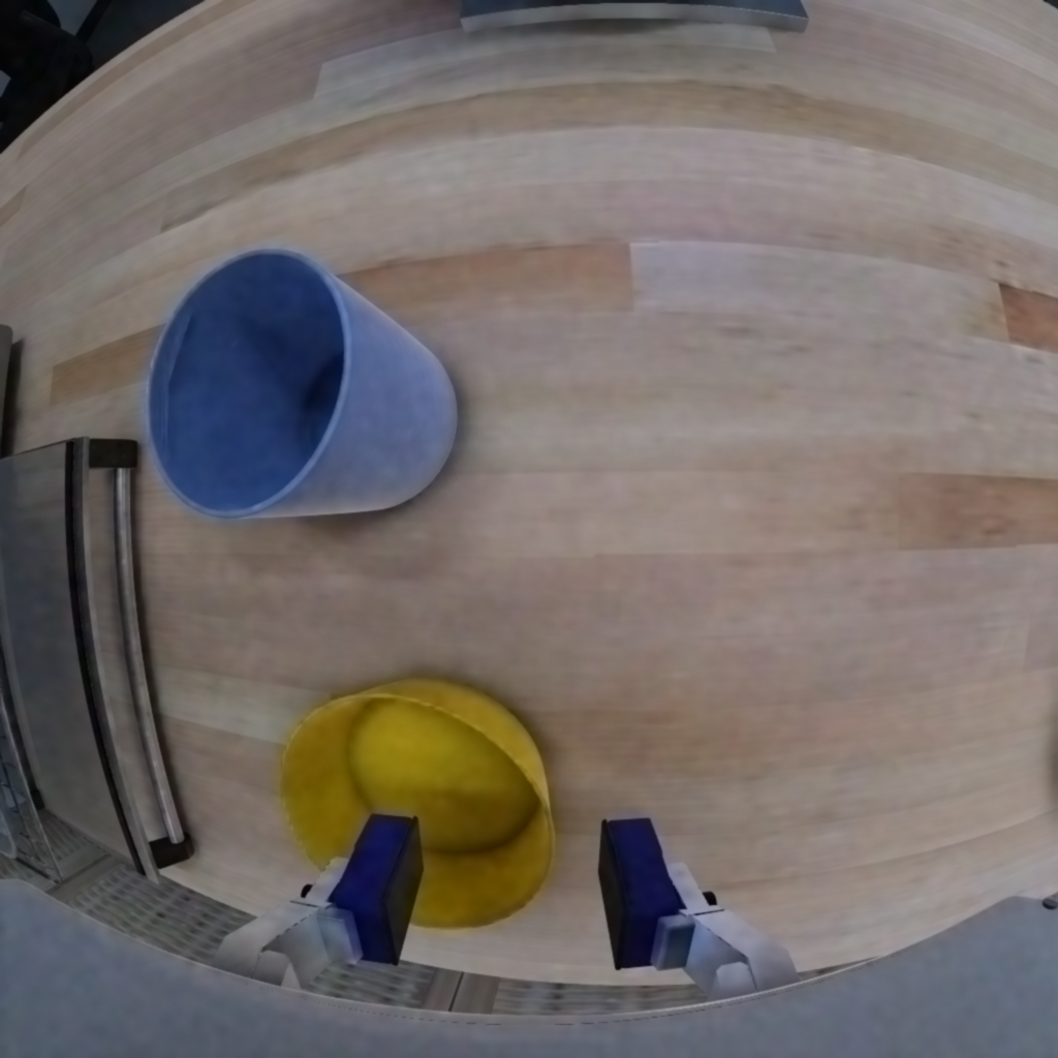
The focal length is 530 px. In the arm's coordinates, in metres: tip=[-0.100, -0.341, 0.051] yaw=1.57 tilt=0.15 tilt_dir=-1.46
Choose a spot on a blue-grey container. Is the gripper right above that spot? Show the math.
Blue-grey container: at (281, 436)
Where the gripper would land: (555, 698)
Offset right in the picture ≈ -0.117 m
Offset up in the picture ≈ 0.114 m
Picture right, in the arm's axes = (cos(yaw), sin(yaw)) = (cos(1.57), sin(1.57)) = (0.001, 1.000)
Picture up, in the arm's axes = (-sin(yaw), cos(yaw)) = (-1.000, 0.001)
Move = offset right * picture right + offset up * picture up = -0.117 * (0.001, 1.000) + 0.114 * (-1.000, 0.001) = (-0.114, -0.117) m
New position = tip + move = (-0.100, -0.341) + (-0.114, -0.117) = (-0.214, -0.458) m
Distance to move = sqrt((-0.114)^2 + (-0.117)^2) = 0.163 m
Lined up (within 0.02 m)? 0.163 >= 0.02, so no
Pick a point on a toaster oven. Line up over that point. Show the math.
Toaster oven: at (56, 631)
Where the gripper would land: (555, 698)
Offset right in the picture ≈ -0.309 m
Offset up in the picture ≈ 0.008 m
Picture right, in the arm's axes = (cos(yaw), sin(yaw)) = (cos(1.57), sin(1.57)) = (0.001, 1.000)
Picture up, in the arm's axes = (-sin(yaw), cos(yaw)) = (-1.000, 0.001)
Move = offset right * picture right + offset up * picture up = -0.309 * (0.001, 1.000) + 0.008 * (-1.000, 0.001) = (-0.008, -0.309) m
New position = tip + move = (-0.100, -0.341) + (-0.008, -0.309) = (-0.108, -0.650) m
Distance to move = sqrt((-0.008)^2 + (-0.309)^2) = 0.309 m
Lined up before the move (within 0.02 m)? 0.309 >= 0.02, so no
